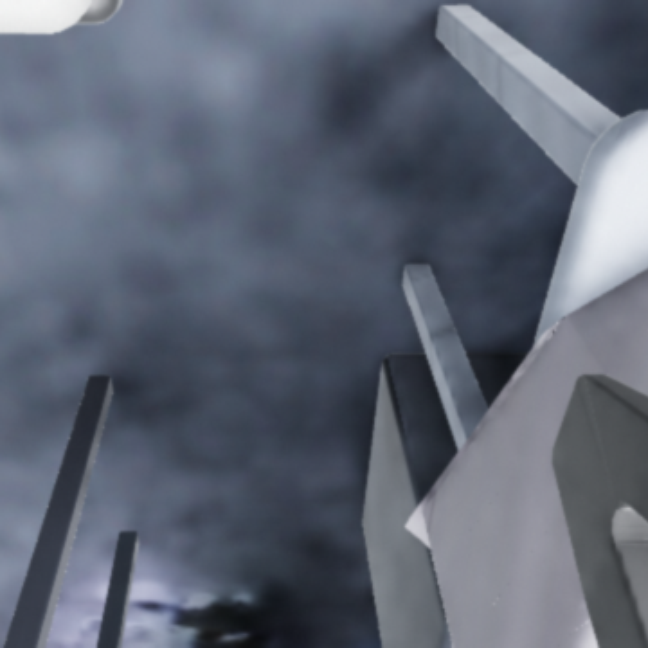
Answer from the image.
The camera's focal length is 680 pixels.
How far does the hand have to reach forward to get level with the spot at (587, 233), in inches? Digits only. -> 9.6
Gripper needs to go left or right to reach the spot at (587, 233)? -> right
